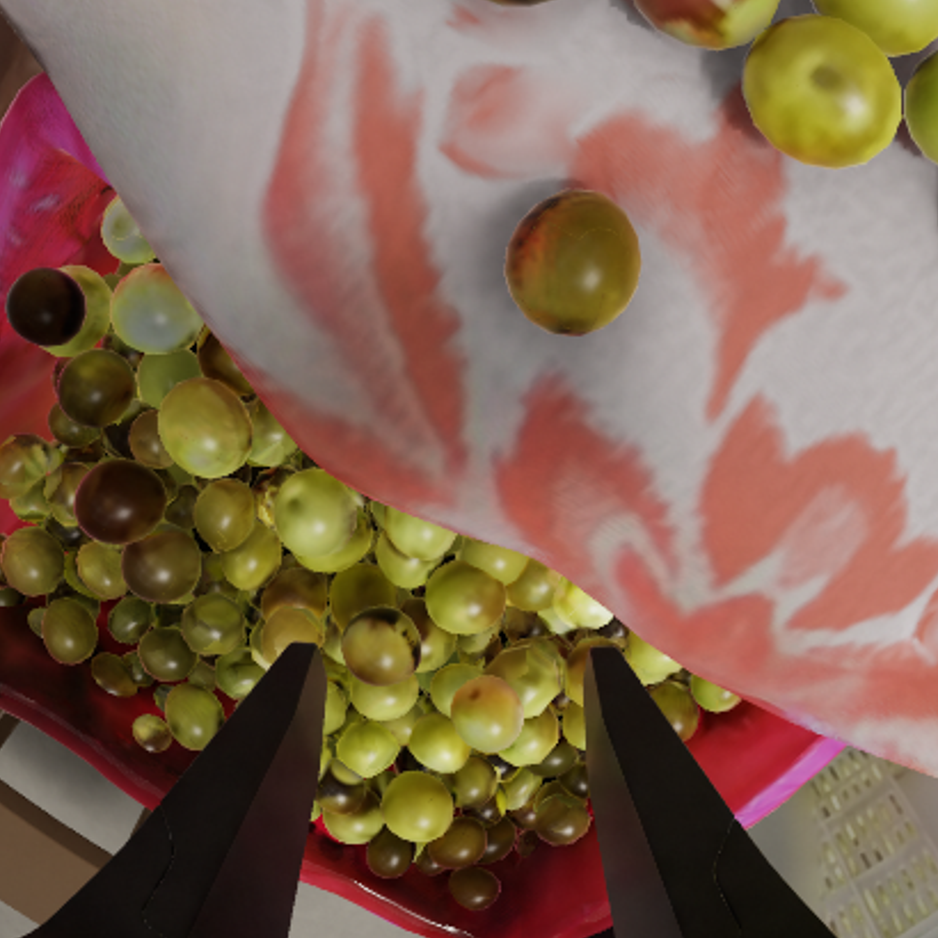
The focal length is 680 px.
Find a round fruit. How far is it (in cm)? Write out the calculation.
Pixel: (547, 266)
Edges: (523, 313), (624, 213)
Span in pixels = sqrt((624 - 523)^2 + (313 - 213)^2) = 142 px
Physical span: about 2.7 cm
Depth = focal length * physical span / span in pixels = 680 * 2.7 / 142 = 12.9 cm
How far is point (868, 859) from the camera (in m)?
0.504
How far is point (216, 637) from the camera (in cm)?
27.3
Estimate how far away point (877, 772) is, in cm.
57.3
